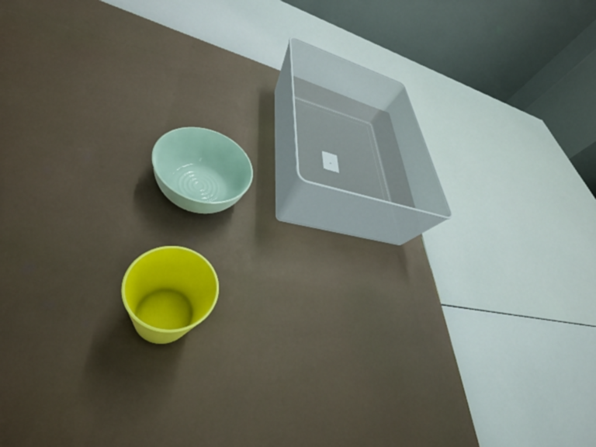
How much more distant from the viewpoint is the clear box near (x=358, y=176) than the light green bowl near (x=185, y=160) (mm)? 144 mm
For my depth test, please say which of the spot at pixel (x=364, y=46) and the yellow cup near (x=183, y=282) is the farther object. the spot at pixel (x=364, y=46)
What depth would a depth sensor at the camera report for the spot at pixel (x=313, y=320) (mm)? 411 mm
